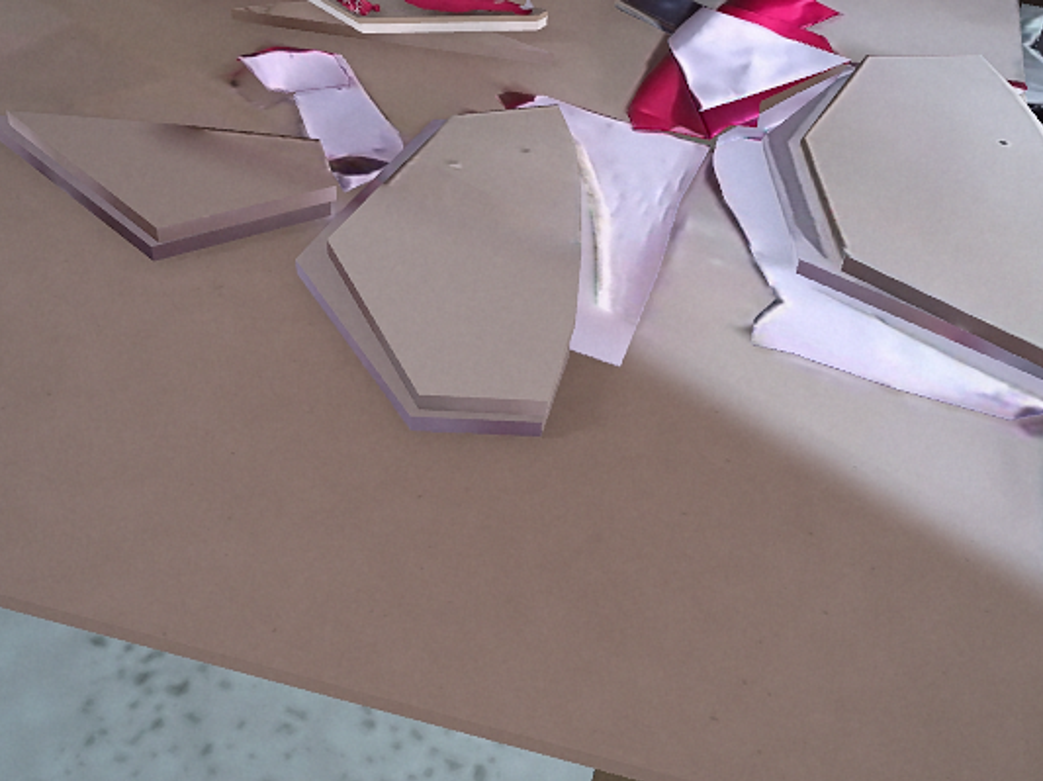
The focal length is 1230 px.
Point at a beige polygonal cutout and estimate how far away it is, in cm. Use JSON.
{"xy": [454, 288], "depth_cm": 101.8}
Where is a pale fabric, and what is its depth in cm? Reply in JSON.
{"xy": [871, 339], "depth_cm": 106.2}
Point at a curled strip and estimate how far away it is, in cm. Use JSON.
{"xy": [339, 130], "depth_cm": 122.4}
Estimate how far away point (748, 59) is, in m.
1.341
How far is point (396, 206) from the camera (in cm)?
109.2
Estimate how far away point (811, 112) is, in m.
1.291
